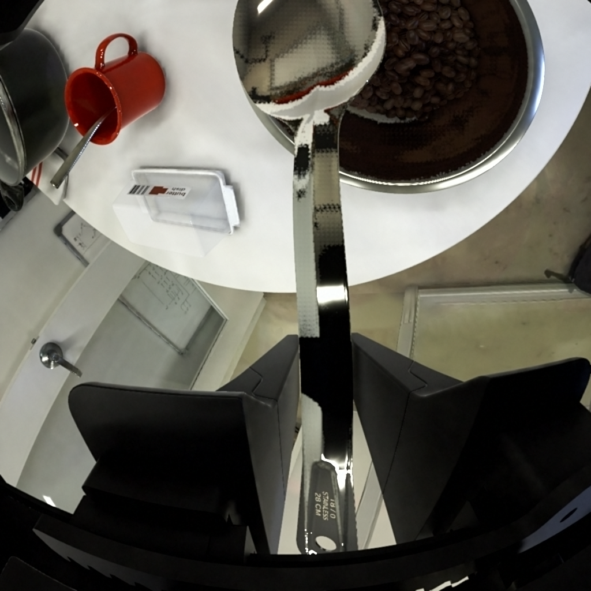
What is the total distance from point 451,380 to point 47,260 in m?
1.35

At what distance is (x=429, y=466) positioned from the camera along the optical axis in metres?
0.05

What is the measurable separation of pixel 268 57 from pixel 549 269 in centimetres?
145.0

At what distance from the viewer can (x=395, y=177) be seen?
0.20 metres

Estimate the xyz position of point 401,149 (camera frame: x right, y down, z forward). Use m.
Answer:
(0.085, -0.117, 0.210)

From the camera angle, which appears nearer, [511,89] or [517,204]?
[511,89]

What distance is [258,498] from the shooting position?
1.56 inches

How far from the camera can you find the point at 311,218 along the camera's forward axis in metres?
0.09

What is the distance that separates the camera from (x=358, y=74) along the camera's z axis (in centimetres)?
8.9

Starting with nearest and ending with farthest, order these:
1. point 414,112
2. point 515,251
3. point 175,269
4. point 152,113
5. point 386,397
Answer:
point 386,397
point 414,112
point 152,113
point 175,269
point 515,251

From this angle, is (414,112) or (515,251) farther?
(515,251)

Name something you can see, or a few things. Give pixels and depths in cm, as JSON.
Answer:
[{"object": "red mug", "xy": [107, 79], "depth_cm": 18.0}, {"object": "spoon", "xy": [307, 50], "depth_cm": 10.0}, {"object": "silver bowl", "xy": [422, 151], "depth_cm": 20.1}, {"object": "container", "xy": [163, 222], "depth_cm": 32.1}]

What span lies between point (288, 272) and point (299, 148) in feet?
1.17

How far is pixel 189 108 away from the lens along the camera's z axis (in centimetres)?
27.3

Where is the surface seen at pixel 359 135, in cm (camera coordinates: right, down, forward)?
(5.3, -13.2, 22.0)

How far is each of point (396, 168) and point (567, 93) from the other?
181 mm

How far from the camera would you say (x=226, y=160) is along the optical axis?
1.050ft

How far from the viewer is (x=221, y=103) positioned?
261 mm
